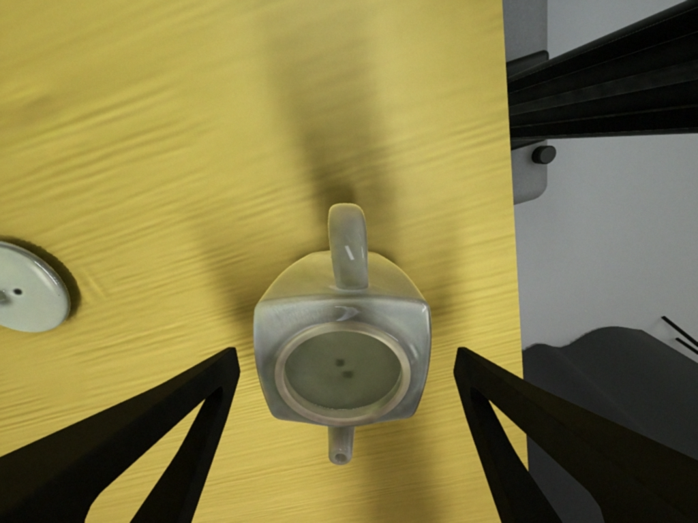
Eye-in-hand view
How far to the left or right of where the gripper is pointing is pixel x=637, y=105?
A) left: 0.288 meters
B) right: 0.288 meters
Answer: B
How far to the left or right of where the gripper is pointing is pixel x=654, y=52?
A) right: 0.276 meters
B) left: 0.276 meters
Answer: A
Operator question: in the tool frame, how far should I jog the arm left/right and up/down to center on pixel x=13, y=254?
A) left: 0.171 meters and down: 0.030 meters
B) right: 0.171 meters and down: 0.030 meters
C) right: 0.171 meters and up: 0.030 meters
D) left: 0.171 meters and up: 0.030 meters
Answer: D
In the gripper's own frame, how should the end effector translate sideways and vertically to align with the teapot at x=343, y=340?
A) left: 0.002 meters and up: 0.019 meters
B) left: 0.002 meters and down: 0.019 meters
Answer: B
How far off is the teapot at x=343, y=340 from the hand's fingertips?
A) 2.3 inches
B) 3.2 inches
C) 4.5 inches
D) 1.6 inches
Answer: D
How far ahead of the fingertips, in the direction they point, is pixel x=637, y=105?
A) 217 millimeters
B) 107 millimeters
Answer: A
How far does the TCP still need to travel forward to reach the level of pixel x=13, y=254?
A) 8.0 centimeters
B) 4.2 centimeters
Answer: B
